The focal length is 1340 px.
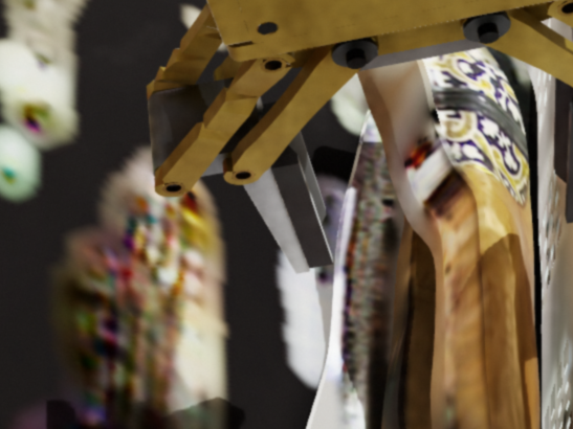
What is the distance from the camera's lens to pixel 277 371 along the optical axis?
500mm

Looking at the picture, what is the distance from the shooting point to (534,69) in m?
0.618

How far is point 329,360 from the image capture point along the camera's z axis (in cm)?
50.5

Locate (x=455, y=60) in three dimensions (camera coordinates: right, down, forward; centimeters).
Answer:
(6.0, -5.5, 47.5)

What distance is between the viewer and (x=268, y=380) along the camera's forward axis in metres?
0.495

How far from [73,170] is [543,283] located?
18.7cm

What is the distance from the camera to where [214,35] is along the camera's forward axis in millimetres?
334

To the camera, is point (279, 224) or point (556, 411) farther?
point (556, 411)

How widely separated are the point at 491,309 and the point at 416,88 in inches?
3.65

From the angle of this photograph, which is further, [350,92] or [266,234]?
[350,92]

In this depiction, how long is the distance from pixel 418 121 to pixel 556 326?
9.1cm

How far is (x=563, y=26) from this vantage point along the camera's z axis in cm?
53.2

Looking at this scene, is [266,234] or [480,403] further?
[266,234]

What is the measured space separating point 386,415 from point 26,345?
0.431 ft

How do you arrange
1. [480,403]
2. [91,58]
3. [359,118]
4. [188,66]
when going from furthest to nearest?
[359,118] → [91,58] → [480,403] → [188,66]

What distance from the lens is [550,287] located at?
504 millimetres

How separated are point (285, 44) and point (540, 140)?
0.309 metres

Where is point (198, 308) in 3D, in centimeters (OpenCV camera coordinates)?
(-3.2, 3.4, 49.1)

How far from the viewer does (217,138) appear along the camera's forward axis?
0.325 meters

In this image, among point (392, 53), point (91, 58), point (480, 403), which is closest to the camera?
point (392, 53)

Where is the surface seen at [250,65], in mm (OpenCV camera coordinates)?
(-8, -33, 299)

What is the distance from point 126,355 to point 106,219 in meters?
0.052

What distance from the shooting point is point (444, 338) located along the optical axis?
0.425 m
